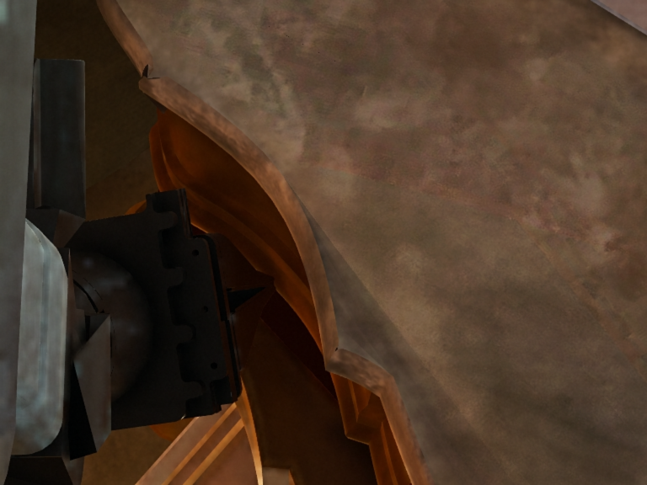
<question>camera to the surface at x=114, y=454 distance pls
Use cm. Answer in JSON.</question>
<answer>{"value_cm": 124.3}</answer>
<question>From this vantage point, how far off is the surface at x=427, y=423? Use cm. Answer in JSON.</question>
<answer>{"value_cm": 68.3}</answer>
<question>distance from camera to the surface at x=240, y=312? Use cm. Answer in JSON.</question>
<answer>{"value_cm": 73.6}</answer>
